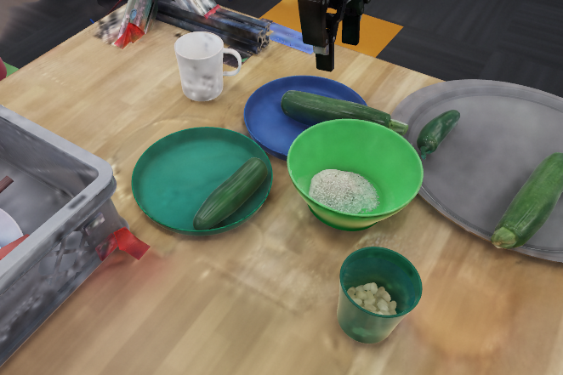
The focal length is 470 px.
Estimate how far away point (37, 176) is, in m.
0.64
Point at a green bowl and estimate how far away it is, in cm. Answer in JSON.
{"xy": [331, 138], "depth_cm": 61.7}
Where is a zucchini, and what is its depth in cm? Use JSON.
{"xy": [518, 223], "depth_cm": 52.9}
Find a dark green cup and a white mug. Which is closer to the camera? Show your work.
Dark green cup: at (370, 264), depth ≈ 48.3 cm
White mug: at (190, 48), depth ≈ 73.2 cm
Comparison: 48.3 < 73.2
Closer: dark green cup
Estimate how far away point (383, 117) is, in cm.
61.9
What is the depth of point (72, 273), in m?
0.52
